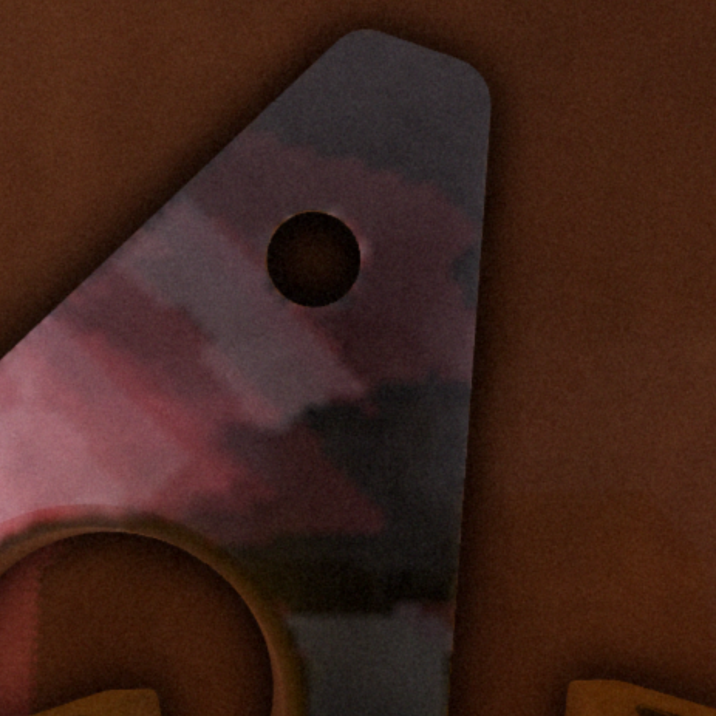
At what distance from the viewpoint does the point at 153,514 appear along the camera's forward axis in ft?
0.286

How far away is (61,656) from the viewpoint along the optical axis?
96 mm

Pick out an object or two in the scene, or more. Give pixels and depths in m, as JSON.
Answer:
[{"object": "triangular bracket", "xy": [365, 472], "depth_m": 0.086}]

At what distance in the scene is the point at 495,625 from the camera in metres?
0.095

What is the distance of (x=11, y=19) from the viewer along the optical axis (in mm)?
91

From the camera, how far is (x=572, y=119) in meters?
0.091

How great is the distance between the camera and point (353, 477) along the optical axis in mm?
86

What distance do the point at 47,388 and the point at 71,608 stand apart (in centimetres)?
2.6

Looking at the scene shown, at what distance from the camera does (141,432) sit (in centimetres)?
8.7

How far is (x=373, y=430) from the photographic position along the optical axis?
0.086 m

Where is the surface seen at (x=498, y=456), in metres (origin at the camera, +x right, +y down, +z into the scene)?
(0.015, 0.011, 0.093)

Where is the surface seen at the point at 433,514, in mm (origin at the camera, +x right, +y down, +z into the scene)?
(8, 16, 86)

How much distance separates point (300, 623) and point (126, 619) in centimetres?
2.2

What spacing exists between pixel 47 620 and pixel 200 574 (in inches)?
0.71
